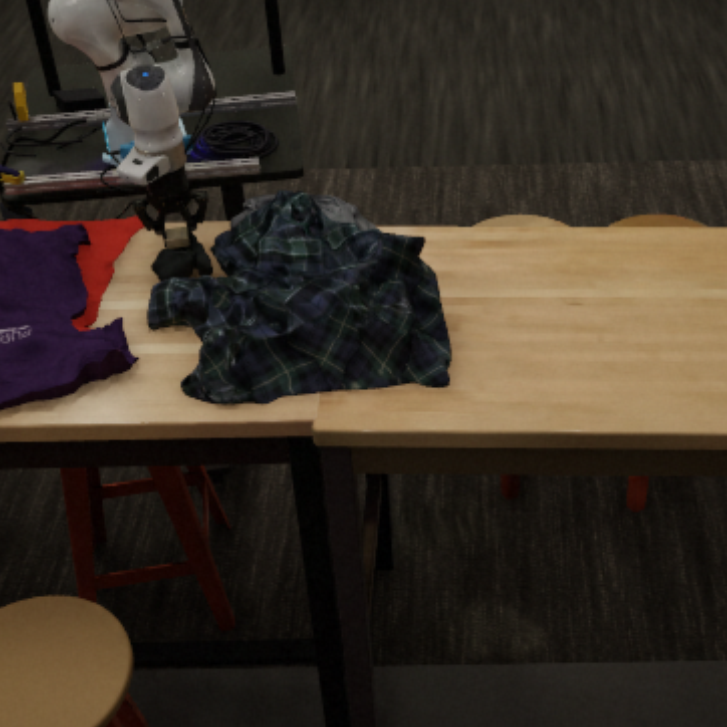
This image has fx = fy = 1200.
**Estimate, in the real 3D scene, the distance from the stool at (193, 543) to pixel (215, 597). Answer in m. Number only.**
0.18

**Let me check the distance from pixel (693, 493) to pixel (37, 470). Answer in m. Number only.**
1.79

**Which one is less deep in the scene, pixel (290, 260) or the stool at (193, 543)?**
pixel (290, 260)

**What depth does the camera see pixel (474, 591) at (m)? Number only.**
2.95

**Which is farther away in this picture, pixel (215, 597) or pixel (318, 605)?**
pixel (215, 597)

